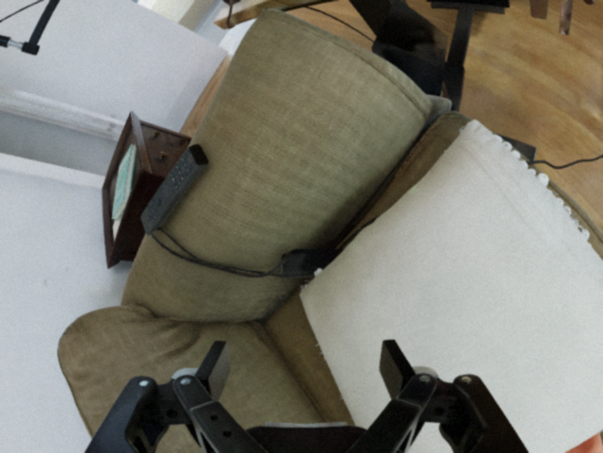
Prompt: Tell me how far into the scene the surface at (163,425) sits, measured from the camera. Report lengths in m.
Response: 0.09

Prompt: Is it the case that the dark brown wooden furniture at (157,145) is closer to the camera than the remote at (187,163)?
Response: No

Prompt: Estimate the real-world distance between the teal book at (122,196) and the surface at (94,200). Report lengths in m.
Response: 0.48

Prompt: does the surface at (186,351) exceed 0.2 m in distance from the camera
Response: Yes

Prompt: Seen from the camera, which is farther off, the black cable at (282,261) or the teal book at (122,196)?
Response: teal book

